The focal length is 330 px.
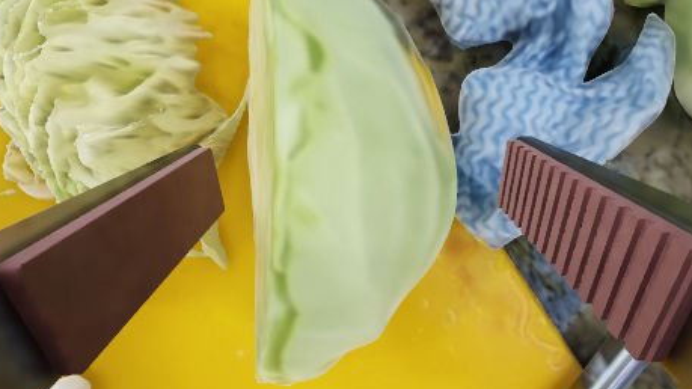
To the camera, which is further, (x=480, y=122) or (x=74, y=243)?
(x=480, y=122)

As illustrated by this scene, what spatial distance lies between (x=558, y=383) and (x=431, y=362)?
0.07 m

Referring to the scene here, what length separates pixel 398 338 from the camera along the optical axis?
0.566ft

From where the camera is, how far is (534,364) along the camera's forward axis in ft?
0.55

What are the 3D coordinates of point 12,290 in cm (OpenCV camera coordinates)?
(-4.1, 1.2, 4.2)

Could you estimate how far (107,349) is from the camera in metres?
0.18

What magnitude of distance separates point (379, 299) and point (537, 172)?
5.3 centimetres

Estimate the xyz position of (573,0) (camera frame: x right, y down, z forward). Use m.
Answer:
(0.101, -0.085, 0.144)

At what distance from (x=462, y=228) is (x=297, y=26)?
0.430ft

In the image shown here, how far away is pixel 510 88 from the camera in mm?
150

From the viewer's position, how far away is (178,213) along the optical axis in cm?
7.6

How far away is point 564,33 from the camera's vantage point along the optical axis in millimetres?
154

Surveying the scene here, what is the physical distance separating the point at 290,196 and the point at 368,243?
0.02m

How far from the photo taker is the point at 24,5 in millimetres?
148

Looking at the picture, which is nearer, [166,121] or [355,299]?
[355,299]

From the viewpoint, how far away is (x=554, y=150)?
7.4 centimetres

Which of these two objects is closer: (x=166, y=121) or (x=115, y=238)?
(x=115, y=238)
